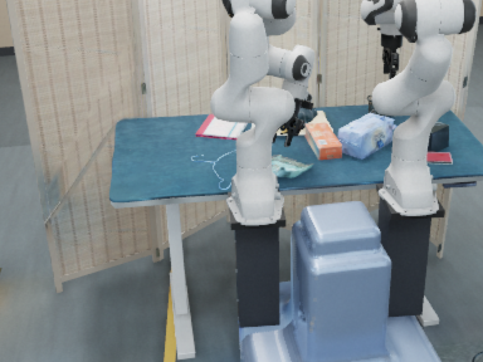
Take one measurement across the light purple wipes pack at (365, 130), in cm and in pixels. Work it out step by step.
Actual size: about 13.2 cm
Opposite edges: (359, 119), (376, 150)
Size in the image = sqrt((376 - 359)^2 + (150 - 119)^2) = 35 px
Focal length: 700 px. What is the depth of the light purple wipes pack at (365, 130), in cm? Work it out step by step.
Depth = focal length * actual size / size in the image = 700 * 13.2 / 35 = 264.0 cm
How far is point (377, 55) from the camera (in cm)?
326.2
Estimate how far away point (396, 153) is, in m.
2.23
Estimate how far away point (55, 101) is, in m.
2.79
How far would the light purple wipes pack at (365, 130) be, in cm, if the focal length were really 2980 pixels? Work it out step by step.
Depth = focal length * actual size / size in the image = 2980 * 13.2 / 35 = 1123.9 cm
